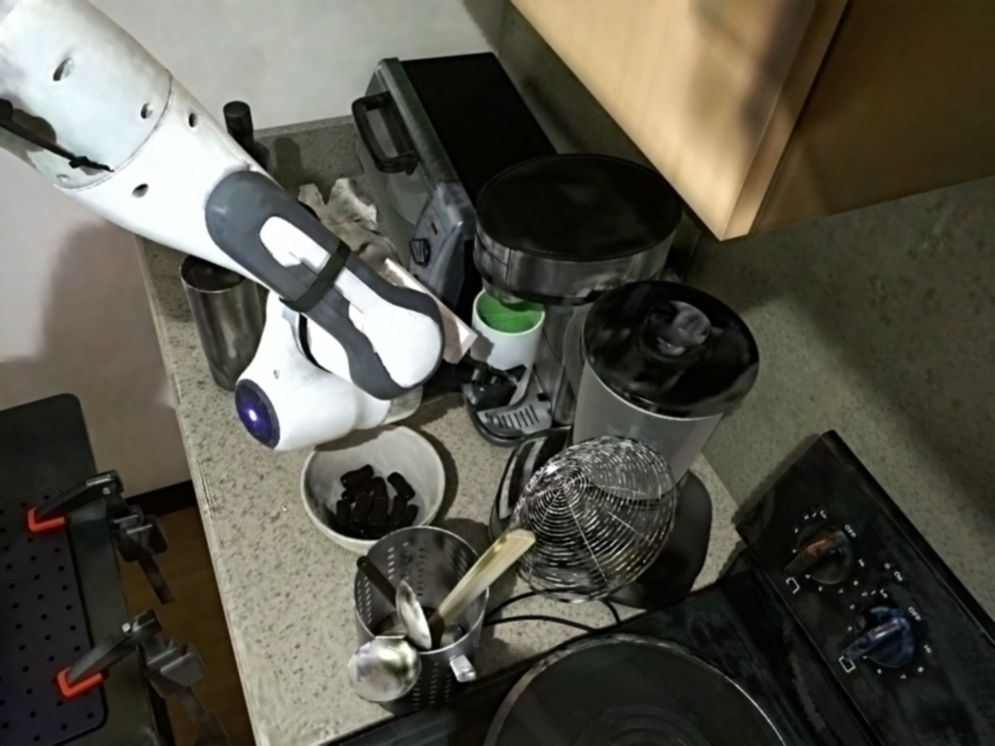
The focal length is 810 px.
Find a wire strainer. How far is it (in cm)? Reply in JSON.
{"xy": [527, 583], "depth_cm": 65.7}
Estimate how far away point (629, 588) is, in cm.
87.3
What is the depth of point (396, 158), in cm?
105.1
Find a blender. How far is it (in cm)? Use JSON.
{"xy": [673, 327], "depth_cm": 69.3}
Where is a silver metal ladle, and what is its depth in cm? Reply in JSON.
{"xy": [398, 675], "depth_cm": 65.7}
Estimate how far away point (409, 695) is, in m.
0.75
